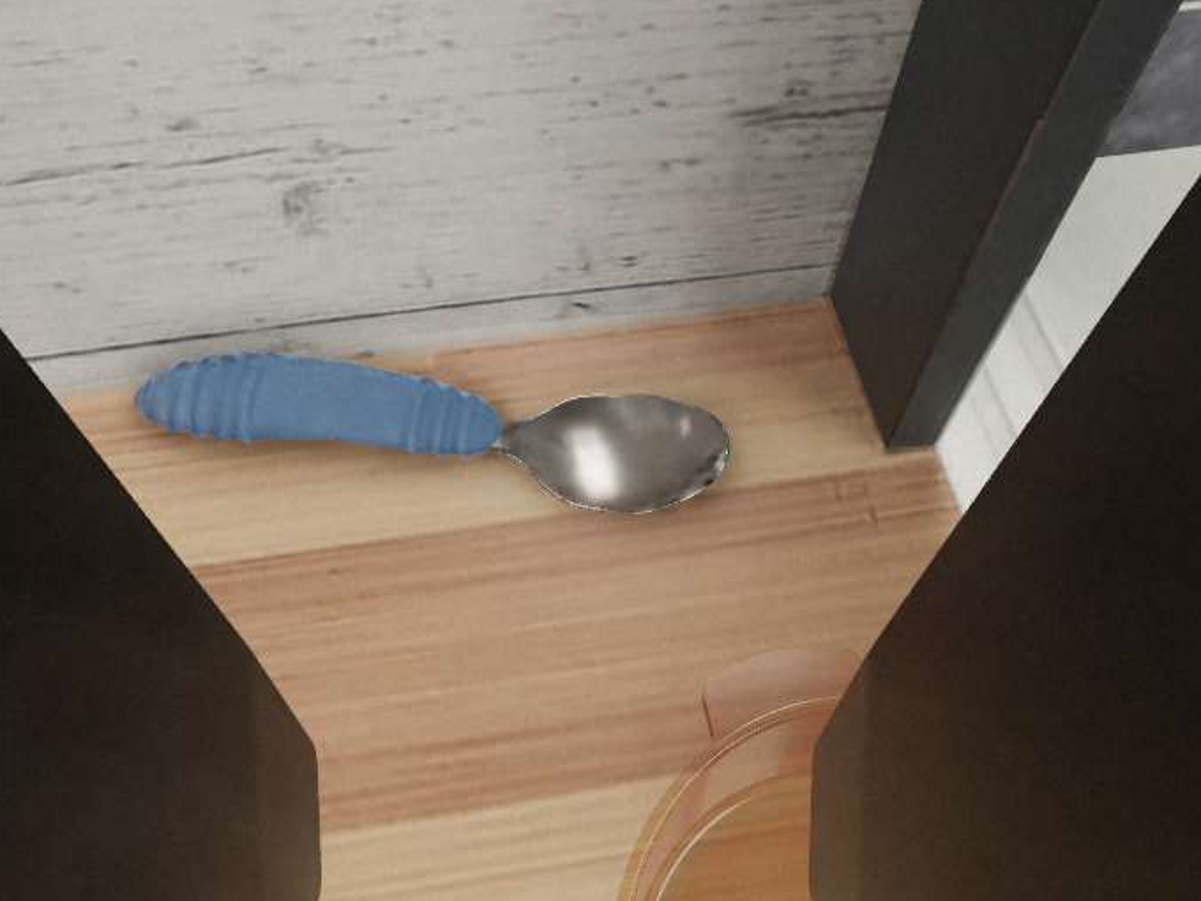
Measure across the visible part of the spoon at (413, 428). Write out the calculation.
Real size ≈ 13.5 cm
Endpoints: (134, 396), (725, 464)
Size in the image = √((725 − 134)² + (464 − 396)²) = 595 px
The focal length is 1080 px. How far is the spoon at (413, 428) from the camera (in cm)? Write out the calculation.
Depth = focal length × real size ÷ size in the image = 1080 × 13.5 ÷ 595 = 24.5 cm
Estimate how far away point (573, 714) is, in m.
0.219
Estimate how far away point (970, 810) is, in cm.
5.0
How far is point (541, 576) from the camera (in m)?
0.235
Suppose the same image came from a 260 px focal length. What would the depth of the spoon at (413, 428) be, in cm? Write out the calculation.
Depth = focal length × real size ÷ size in the image = 260 × 13.5 ÷ 595 = 5.9 cm
